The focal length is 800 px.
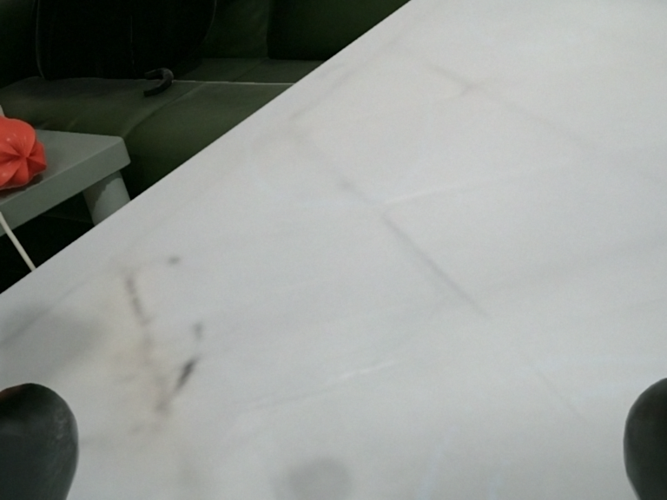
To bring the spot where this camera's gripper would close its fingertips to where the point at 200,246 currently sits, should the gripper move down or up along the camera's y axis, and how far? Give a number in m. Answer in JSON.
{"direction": "up", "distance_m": 0.028}

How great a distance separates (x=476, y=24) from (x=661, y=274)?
0.34 meters

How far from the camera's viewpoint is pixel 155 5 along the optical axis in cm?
172.7

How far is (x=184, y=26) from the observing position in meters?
1.74

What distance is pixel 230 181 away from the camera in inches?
16.25

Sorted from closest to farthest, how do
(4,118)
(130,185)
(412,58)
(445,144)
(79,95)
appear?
1. (445,144)
2. (412,58)
3. (4,118)
4. (130,185)
5. (79,95)

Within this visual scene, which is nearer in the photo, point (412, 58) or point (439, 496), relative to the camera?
point (439, 496)

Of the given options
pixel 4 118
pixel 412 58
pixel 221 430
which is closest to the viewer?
pixel 221 430

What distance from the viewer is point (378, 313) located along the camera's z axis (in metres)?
0.29

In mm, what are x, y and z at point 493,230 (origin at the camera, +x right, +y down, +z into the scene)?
(67, -8, 334)

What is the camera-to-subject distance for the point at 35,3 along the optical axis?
184.2 centimetres

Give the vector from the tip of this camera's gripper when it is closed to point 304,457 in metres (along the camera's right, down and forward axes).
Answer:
(-0.011, 0.036, 0.130)

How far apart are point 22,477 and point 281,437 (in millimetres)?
162

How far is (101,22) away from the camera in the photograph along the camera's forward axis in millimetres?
1772

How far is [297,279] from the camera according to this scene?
32.4 cm

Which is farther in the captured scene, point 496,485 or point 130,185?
point 130,185

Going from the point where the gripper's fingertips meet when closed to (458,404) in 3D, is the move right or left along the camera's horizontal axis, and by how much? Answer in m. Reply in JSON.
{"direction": "right", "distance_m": 0.037}

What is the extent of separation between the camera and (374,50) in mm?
565

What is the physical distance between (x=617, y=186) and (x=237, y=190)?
182 millimetres

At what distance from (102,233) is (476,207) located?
17.8 cm

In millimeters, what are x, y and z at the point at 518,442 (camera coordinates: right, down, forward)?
(54, 56, 230)

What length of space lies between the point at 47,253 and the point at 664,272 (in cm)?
169.7

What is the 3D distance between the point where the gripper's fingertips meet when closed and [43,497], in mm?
39

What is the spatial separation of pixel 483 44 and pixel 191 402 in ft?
1.21

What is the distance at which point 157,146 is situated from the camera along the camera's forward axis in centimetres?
145.2

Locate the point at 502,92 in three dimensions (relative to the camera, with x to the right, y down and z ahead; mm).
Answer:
(99, -92, 466)

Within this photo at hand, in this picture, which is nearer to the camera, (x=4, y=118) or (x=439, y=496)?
(x=439, y=496)
